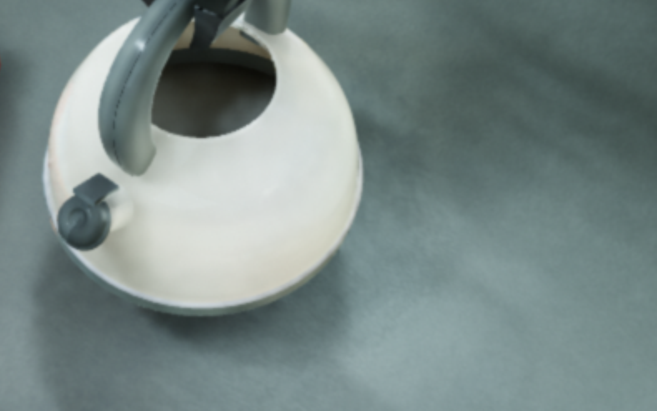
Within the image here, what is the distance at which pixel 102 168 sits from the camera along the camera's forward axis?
0.553 meters

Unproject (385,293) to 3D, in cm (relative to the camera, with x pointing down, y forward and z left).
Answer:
(3.6, 64.0, -2.3)

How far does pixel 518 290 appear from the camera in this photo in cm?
64.4

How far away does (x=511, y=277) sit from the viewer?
0.647 m

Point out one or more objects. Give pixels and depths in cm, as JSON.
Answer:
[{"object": "cream kettle", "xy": [132, 142], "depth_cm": 52.3}]

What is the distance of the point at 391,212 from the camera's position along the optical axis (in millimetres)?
662

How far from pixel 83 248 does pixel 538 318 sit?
0.201 meters

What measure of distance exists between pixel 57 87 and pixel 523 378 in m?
0.244

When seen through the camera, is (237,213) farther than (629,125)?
No

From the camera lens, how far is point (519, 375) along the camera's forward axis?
24.52 inches

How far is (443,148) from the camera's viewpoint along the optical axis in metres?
0.682

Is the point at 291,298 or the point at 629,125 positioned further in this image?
the point at 629,125

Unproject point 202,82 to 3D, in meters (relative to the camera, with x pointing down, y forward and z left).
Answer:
(-0.051, 0.643, 0.053)

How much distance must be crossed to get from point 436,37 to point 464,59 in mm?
17

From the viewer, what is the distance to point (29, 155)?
66.9 centimetres

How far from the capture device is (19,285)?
0.633 meters

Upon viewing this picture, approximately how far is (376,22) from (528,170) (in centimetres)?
10.4

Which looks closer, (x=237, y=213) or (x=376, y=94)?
(x=237, y=213)
